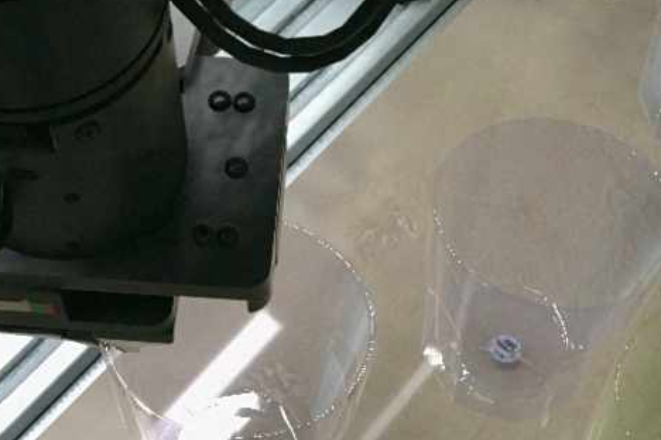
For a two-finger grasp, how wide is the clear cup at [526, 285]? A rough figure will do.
~3 in
